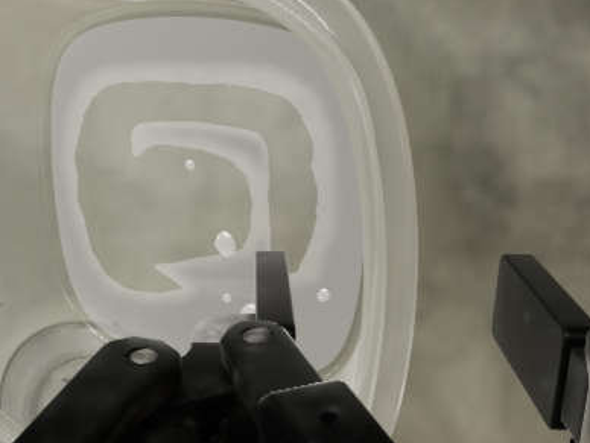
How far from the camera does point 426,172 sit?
0.219m

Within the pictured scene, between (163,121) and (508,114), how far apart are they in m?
0.114

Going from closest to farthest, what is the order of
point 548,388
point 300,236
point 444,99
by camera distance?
1. point 548,388
2. point 444,99
3. point 300,236

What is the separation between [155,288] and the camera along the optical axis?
0.268m

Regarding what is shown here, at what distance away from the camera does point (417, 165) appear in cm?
21.9

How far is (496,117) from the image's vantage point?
207 mm

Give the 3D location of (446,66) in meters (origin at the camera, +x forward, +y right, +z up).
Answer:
(0.207, 0.044, 0.045)

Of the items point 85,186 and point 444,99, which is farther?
point 85,186

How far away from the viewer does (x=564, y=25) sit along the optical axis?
193mm

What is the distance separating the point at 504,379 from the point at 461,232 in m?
0.050

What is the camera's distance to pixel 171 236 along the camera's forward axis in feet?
0.843

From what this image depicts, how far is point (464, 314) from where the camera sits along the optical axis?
0.752ft

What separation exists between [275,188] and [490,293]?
0.076 m

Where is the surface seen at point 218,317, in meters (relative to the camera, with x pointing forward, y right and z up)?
(0.136, -0.015, -0.018)

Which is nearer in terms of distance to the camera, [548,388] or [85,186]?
[548,388]

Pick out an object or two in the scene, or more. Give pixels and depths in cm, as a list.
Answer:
- rectangular plastic container [12, 52]: 23.5 cm

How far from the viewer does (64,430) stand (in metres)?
0.095
